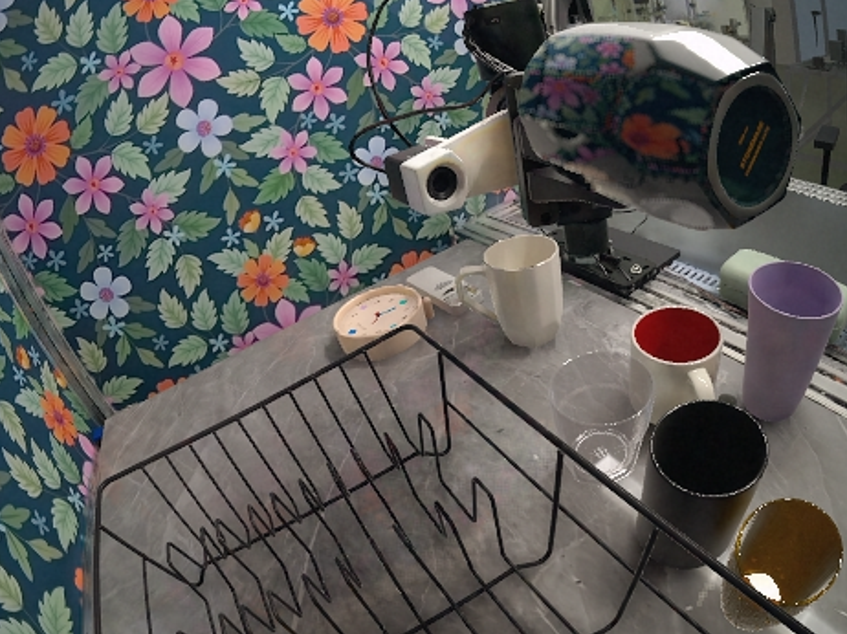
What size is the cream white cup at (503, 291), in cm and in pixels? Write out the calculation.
Actual size ≈ 11.8 cm
Opposite edges: (456, 291), (562, 291)
Apparent size = 562 − 456 = 106 px
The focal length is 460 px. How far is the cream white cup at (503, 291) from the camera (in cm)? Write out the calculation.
Distance from the camera = focal length × actual size ÷ apparent size = 460 × 11.8 ÷ 106 = 51.2 cm
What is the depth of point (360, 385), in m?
0.551
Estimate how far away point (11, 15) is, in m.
0.406
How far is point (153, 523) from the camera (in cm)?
42.4
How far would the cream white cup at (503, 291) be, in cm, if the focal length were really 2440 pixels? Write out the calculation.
Distance from the camera = focal length × actual size ÷ apparent size = 2440 × 11.8 ÷ 106 = 271.6 cm
